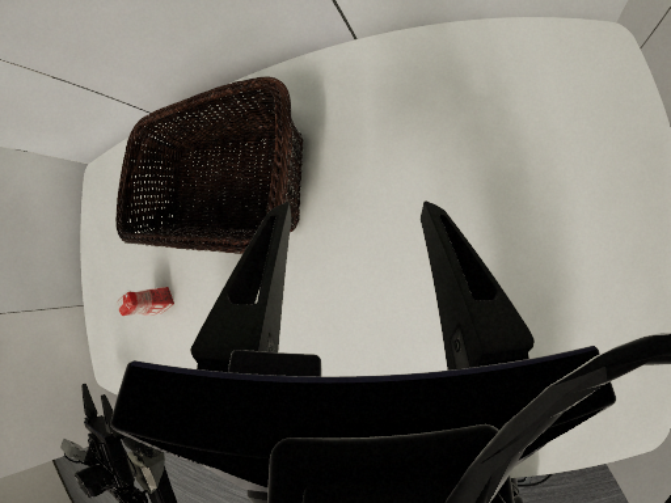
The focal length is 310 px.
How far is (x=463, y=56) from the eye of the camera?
1.010ft

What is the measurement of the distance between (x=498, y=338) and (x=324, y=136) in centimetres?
35.1

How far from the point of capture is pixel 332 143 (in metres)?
0.369

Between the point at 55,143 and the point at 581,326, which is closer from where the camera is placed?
the point at 581,326

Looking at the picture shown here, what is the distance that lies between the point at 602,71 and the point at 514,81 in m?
0.135

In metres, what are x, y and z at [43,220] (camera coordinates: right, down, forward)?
(-0.739, -0.078, 0.536)

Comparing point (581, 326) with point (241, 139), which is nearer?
point (581, 326)

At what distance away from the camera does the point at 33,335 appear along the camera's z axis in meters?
0.475

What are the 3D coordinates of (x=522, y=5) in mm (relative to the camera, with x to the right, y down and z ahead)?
(240, -315, 257)

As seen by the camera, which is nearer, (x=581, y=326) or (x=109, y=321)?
(x=581, y=326)

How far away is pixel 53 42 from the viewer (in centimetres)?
21.7

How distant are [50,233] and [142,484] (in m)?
0.640

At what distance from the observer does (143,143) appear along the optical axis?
39.6cm

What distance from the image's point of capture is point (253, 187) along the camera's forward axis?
0.411 m

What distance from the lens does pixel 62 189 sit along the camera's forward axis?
59.0 cm

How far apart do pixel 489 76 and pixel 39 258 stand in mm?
970

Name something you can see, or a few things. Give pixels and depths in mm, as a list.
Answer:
- dark brown woven basket [286, 142]: 277 mm

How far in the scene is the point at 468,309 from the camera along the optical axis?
0.077 meters
